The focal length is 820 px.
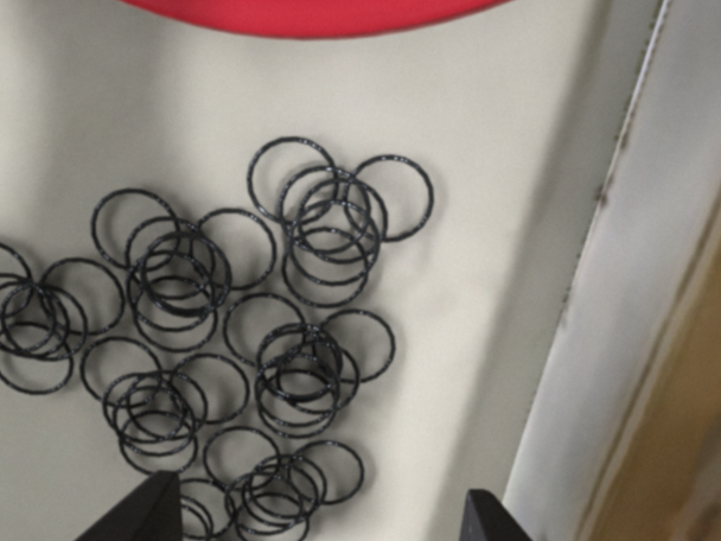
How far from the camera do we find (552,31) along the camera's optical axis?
160 millimetres

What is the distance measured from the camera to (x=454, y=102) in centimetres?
16.5

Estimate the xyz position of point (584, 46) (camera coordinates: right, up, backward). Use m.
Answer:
(0.043, 0.043, -0.162)

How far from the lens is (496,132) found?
0.551 feet

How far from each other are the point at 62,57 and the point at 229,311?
0.201 ft

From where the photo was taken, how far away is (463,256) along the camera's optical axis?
17.8 cm

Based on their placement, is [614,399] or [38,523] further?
[38,523]

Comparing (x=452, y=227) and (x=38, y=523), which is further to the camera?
(x=38, y=523)

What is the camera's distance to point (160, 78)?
16.3 centimetres

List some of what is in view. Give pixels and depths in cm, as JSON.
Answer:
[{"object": "dark ring", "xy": [167, 453], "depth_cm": 18.6}]

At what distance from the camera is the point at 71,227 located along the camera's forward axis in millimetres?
175

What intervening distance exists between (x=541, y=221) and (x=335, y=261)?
0.045 meters

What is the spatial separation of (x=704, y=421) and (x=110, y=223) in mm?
121

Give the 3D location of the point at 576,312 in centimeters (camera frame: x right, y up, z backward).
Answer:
(4.6, -0.9, -17.5)

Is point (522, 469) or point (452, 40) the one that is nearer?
point (452, 40)

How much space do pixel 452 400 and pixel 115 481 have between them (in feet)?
0.278

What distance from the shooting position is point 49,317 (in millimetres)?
180

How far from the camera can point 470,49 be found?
162mm
